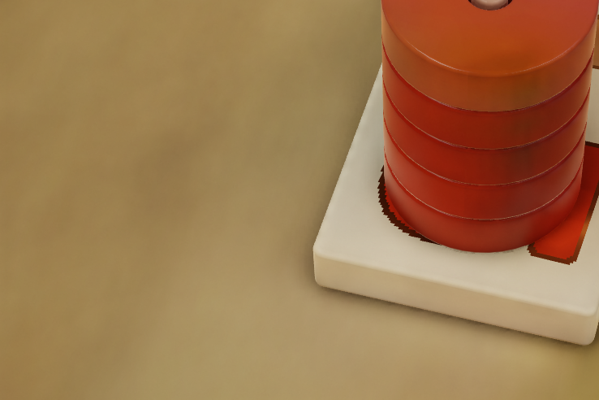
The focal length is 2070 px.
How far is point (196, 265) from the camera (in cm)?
39.4
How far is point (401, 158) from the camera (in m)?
0.373
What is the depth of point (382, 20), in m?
0.355
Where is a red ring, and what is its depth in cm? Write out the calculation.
Pixel: (527, 57)
Endpoints: (381, 13), (598, 13)
Size in the image = 598 - 381 = 217 px
True size ≈ 3.7 cm
Depth = focal length * true size / size in the image = 2070 * 3.7 / 217 = 35.3 cm
